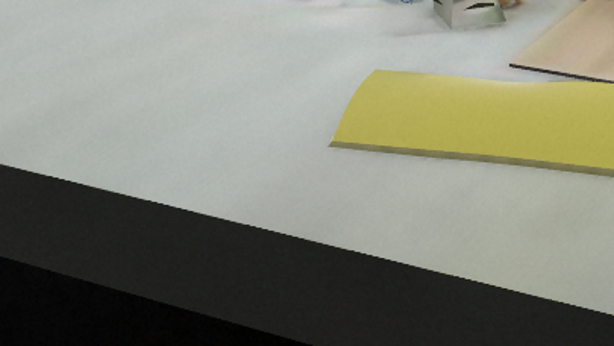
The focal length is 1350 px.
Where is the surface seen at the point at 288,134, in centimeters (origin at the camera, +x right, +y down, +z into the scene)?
(-2.6, -5.5, 193.6)

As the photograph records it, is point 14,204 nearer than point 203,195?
No

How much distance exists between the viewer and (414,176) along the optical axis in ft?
5.894

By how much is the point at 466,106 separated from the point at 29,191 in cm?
62.7

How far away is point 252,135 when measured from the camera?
193.5 centimetres

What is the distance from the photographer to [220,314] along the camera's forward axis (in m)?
1.770

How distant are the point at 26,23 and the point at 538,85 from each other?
937 mm

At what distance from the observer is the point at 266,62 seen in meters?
2.199

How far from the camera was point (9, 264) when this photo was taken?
3.192 m

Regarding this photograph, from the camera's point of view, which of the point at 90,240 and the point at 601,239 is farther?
the point at 90,240

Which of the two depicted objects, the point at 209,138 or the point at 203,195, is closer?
the point at 203,195

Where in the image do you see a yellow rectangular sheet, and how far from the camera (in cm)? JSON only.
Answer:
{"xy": [416, 113], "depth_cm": 194.5}

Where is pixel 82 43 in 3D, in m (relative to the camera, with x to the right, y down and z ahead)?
(-0.380, -0.220, 2.309)

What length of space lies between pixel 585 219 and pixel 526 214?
0.073 metres

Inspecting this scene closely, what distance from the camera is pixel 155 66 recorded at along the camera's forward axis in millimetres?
2201

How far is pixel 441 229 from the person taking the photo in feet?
5.439

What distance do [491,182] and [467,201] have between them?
64mm

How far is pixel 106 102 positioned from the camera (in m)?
2.065
